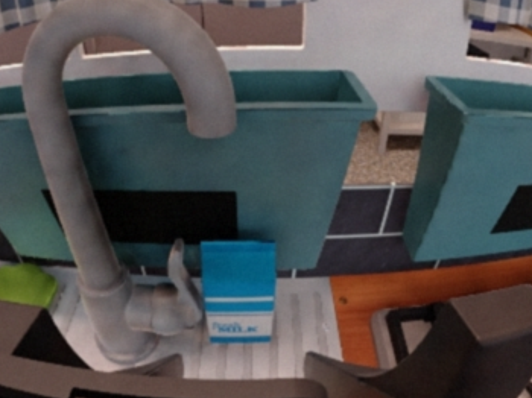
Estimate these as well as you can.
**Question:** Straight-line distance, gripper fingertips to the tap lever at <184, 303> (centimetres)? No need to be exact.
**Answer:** 8 cm

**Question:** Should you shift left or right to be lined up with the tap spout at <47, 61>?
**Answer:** left

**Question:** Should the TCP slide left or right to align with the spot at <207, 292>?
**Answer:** left

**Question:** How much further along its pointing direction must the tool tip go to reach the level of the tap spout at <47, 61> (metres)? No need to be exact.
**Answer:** 0.03 m

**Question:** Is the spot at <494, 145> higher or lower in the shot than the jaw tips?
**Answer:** higher

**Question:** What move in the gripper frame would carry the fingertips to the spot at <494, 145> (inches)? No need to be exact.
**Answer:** right 6 in, up 3 in, forward 2 in

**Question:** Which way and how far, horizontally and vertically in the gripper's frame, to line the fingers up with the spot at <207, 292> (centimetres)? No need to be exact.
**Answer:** left 2 cm, down 2 cm

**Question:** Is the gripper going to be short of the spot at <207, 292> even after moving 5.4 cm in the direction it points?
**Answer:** yes

